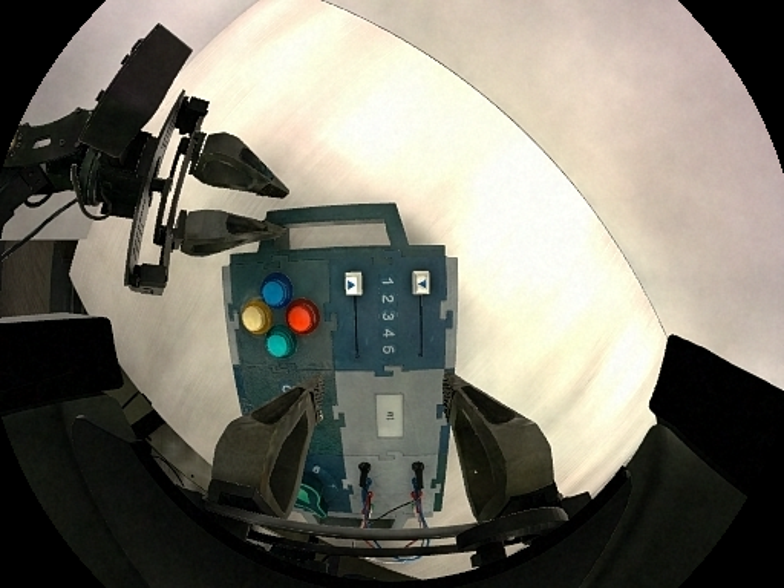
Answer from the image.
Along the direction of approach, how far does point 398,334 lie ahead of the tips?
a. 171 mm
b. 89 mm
b
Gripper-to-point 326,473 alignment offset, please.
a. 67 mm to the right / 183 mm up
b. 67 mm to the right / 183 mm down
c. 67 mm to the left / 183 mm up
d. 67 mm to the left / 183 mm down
d
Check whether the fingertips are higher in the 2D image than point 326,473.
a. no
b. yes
b
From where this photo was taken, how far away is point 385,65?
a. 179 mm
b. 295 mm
b
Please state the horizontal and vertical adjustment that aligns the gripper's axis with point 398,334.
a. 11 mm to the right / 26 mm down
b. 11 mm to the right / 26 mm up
a
